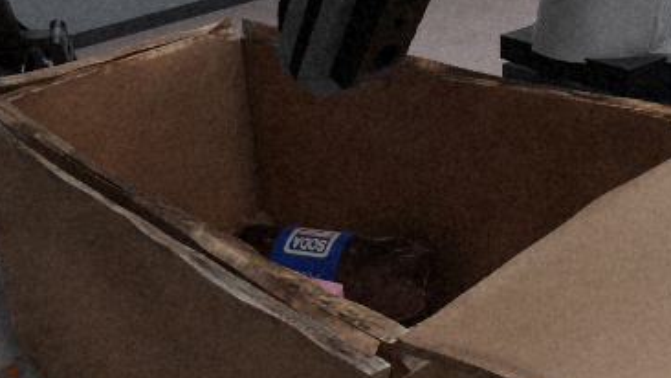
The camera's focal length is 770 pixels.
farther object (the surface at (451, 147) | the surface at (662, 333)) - The surface at (451, 147).
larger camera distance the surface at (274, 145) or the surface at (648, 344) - The surface at (274, 145).
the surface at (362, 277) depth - 43.5 cm.
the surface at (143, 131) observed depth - 52.1 cm.
